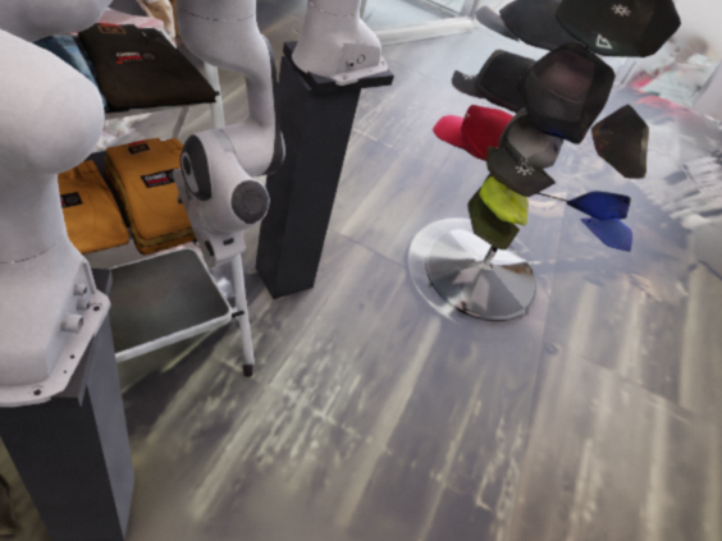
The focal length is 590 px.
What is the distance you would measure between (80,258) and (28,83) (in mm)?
298

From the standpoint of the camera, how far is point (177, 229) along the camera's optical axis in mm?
1211

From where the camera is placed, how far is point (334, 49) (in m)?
1.268

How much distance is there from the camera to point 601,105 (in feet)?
4.389

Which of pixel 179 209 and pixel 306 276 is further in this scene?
pixel 306 276

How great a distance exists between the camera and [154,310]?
147.5cm

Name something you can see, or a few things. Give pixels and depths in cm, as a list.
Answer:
- dark folded pants [146, 64]: 119.5 cm
- mustard pants [124, 195]: 125.8 cm

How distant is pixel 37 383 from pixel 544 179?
1204mm

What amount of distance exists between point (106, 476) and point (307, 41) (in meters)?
0.945

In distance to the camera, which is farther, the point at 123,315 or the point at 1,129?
the point at 123,315

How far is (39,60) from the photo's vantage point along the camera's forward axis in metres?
0.516

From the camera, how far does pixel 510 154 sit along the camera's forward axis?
150.1 cm

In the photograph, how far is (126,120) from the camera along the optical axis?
2200 millimetres

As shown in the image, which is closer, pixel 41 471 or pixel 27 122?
pixel 27 122

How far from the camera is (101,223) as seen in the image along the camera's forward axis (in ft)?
4.023

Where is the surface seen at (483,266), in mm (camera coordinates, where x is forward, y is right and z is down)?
(2076, 430, -14)

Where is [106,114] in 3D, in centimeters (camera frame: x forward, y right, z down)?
(114.6, -48.4, -29.8)

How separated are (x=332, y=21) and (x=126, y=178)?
540 mm
